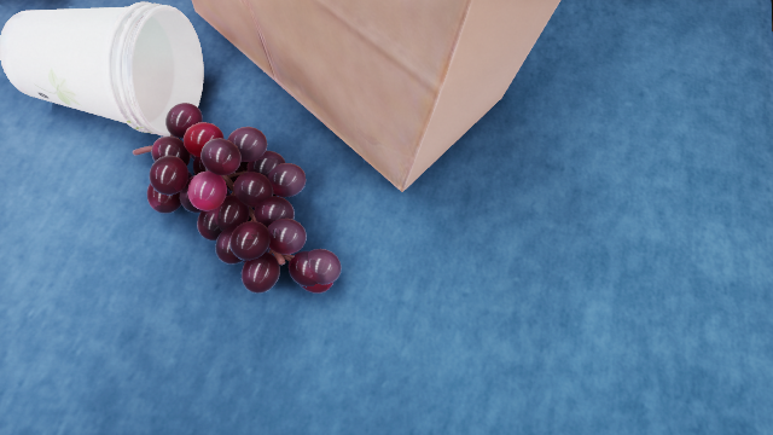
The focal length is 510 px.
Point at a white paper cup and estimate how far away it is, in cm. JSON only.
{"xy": [76, 39], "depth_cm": 28.2}
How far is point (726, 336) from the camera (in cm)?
31.8
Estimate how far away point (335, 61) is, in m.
0.283
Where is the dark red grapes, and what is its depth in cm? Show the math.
Location: (216, 166)
Edge pixels: (168, 136), (335, 280)
Size in the image = sqrt((335 - 168)^2 + (280 - 136)^2) = 221 px
Physical size: about 13.0 cm
Depth = focal length * physical size / size in the image = 510 * 13.0 / 221 = 30.0 cm
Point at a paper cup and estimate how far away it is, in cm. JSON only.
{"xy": [161, 51], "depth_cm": 33.9}
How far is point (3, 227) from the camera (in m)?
0.305
